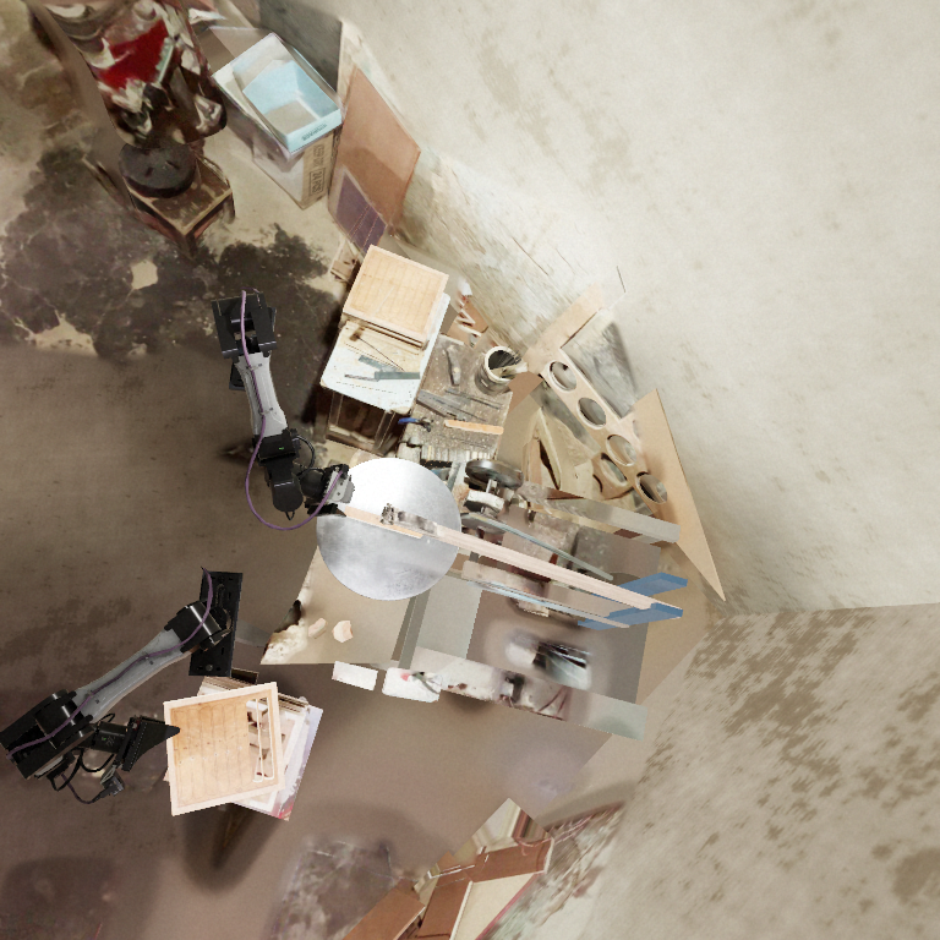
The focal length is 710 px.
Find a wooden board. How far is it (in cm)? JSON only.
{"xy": [409, 301], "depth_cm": 199.0}
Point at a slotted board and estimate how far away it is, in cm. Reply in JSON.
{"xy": [223, 753], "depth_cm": 156.2}
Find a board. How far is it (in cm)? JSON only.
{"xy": [287, 719], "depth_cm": 164.7}
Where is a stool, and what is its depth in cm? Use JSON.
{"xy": [340, 360], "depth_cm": 204.8}
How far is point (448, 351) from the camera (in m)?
2.151
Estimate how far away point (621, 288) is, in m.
1.954
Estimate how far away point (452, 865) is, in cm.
227.3
